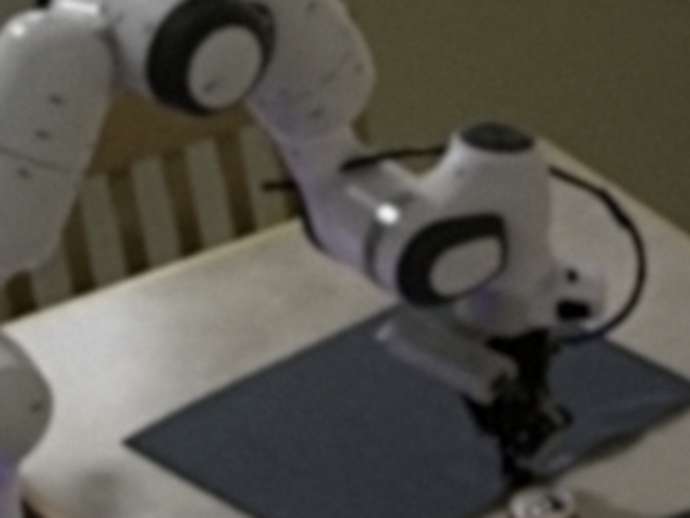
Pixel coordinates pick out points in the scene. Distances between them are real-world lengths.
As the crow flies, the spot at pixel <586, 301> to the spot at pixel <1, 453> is 0.6 m.
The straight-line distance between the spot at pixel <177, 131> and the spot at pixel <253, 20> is 1.0 m.
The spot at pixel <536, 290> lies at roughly 4.6 m from the camera.
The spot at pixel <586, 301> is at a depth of 4.6 m.
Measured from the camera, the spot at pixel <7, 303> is 5.2 m away.
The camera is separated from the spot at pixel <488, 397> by 4.6 m.
